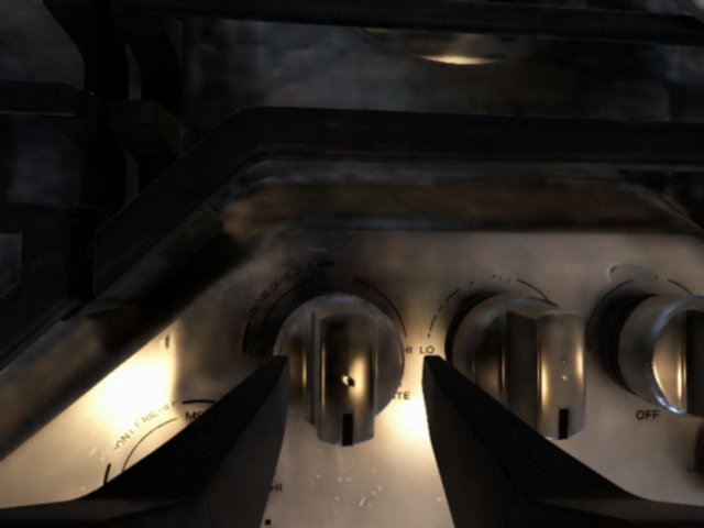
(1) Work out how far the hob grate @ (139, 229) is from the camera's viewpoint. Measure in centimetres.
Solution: 11.6 cm
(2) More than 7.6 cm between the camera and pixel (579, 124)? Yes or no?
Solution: Yes
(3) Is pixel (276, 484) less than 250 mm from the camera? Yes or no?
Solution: Yes
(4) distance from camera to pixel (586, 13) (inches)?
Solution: 5.2 in
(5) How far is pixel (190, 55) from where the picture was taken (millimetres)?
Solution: 185 mm
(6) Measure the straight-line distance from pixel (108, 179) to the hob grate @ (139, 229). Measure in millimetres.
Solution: 43 mm
